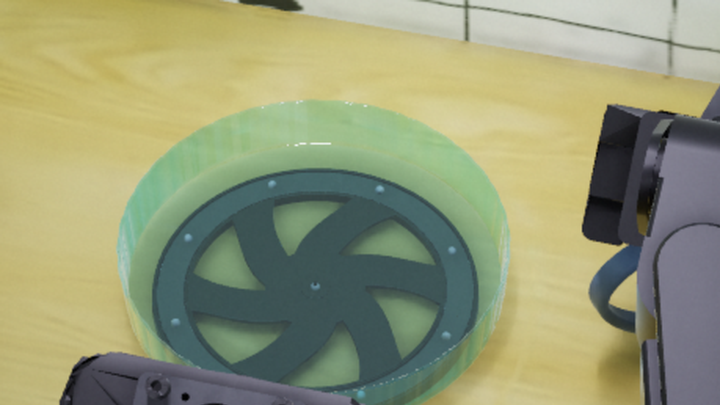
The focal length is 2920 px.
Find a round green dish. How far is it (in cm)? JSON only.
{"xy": [383, 248], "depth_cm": 156.9}
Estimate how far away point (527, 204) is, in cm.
161.0
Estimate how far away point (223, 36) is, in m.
1.696
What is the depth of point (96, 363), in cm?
84.2
